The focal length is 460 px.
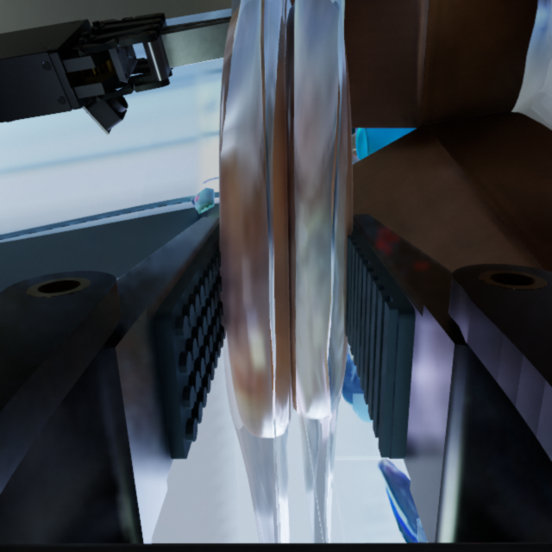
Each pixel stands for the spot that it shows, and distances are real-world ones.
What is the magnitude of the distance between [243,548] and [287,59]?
0.105 meters

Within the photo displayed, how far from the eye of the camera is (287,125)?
0.325ft

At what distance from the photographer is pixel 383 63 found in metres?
0.289

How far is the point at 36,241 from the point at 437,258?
1250 mm

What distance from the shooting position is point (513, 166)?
0.254 meters

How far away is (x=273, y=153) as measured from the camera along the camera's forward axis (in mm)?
92

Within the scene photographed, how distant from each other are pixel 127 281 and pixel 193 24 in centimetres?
33.8

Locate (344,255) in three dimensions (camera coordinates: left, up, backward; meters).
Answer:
(-0.014, 0.004, -0.095)

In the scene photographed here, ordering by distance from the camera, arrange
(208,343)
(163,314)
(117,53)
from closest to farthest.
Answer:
1. (163,314)
2. (208,343)
3. (117,53)

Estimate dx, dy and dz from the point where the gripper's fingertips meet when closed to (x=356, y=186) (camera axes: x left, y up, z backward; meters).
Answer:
(-0.050, 0.056, -0.188)

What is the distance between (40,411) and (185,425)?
3.4 cm

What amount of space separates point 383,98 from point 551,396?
30.7 centimetres

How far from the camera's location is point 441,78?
0.289m

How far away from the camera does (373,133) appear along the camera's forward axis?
742mm

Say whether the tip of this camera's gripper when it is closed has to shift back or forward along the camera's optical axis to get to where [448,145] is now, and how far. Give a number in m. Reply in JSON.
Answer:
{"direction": "forward", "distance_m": 0.168}

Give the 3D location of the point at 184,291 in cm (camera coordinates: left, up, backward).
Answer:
(1.3, -0.2, -6.4)

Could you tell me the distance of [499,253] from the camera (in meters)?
0.208

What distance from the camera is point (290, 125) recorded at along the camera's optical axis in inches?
3.83

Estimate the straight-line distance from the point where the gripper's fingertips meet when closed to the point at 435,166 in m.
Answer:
0.194

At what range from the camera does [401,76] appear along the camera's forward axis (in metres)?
0.290

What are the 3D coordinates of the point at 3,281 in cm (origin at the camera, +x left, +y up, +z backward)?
(68.9, -1.4, -117.1)

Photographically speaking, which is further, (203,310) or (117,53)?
(117,53)

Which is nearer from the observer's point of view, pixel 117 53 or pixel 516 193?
pixel 516 193

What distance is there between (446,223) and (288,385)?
0.162 m

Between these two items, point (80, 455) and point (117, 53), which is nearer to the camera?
point (80, 455)

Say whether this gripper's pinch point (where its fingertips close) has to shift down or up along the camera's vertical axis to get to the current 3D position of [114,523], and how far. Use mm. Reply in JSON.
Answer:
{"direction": "down", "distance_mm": 29}

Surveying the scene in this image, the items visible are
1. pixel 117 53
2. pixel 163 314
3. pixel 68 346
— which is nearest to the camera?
pixel 68 346
